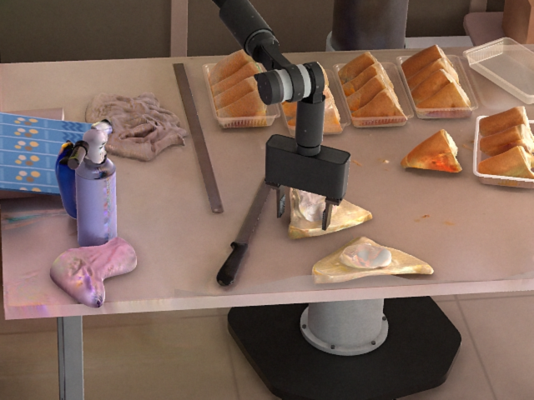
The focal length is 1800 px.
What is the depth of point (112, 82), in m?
3.583
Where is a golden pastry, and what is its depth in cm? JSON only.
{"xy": [435, 157], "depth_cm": 333.3}
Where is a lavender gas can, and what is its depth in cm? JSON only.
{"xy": [101, 212], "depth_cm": 306.5}
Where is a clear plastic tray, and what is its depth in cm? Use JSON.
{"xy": [494, 63], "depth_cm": 370.3}
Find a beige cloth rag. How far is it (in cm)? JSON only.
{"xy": [137, 119], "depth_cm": 340.4}
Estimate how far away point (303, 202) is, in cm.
319.8
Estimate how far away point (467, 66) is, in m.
3.693
